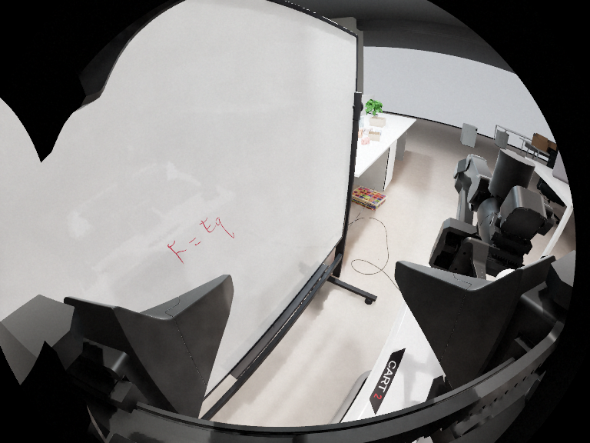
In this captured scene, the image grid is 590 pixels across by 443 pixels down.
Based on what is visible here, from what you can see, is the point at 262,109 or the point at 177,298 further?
the point at 262,109

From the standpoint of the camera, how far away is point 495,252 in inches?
6.66

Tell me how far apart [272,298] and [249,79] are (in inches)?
22.90

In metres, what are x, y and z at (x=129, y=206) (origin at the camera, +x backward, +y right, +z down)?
(-0.222, -0.207, -0.019)

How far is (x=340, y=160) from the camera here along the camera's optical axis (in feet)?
2.45

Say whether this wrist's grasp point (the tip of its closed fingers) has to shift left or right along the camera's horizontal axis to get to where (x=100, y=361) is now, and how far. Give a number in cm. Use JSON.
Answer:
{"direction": "left", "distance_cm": 6.1}

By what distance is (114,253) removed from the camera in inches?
8.49

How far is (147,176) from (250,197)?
0.21 m

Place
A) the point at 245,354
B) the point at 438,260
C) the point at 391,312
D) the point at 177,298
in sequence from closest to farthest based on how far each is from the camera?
1. the point at 177,298
2. the point at 438,260
3. the point at 245,354
4. the point at 391,312

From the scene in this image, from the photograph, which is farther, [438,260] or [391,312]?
[391,312]

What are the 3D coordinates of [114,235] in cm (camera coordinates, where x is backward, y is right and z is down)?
(-21.1, -22.7, 1.8)

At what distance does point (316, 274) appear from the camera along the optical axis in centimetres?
91.4

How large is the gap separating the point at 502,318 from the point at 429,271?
4.2 centimetres

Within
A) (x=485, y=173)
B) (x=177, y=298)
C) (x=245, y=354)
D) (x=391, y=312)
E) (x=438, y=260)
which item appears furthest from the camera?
(x=391, y=312)

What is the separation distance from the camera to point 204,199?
1.073 feet

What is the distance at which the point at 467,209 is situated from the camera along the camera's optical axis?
410 millimetres

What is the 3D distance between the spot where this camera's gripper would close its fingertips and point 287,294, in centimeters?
66.7

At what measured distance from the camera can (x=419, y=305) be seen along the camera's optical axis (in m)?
0.08

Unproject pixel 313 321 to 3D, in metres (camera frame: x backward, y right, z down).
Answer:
(-1.186, 0.105, 0.576)

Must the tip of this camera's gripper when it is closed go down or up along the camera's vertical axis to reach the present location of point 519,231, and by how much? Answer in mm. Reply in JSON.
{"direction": "up", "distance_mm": 19}

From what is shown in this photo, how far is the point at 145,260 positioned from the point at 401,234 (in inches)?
74.45

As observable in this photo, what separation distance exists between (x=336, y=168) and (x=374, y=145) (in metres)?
0.90

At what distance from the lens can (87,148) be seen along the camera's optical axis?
0.15 metres

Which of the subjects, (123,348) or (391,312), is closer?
(123,348)

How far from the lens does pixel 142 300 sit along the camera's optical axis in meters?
0.27

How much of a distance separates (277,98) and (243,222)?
254mm

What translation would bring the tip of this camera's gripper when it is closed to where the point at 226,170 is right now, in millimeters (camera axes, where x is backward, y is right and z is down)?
(-235, -124, -114)
